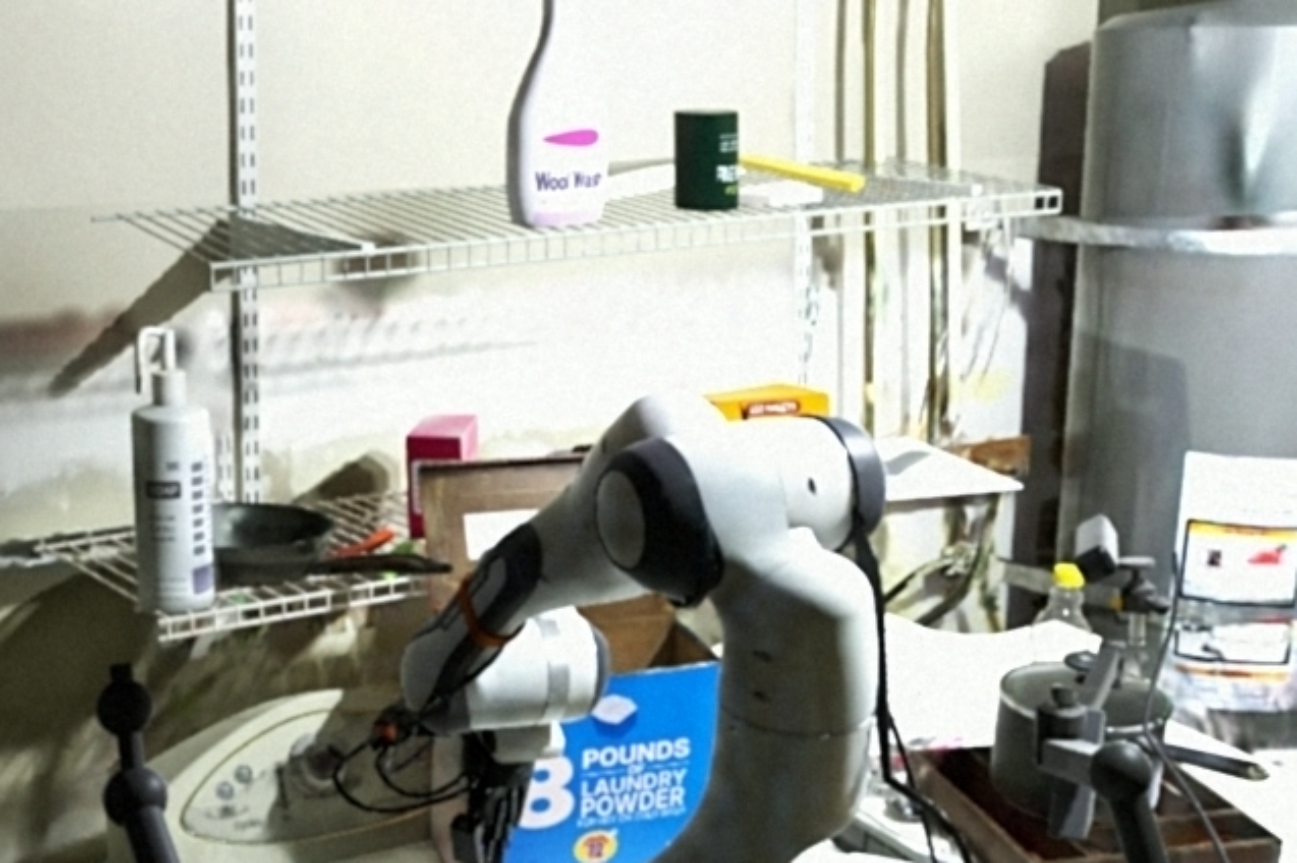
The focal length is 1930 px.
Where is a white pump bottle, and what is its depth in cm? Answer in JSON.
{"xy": [182, 438], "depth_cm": 198.4}
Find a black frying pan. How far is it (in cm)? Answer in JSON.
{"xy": [243, 556], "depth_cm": 207.9}
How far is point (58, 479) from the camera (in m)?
2.273
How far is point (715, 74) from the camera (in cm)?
267.5
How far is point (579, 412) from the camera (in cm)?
266.3
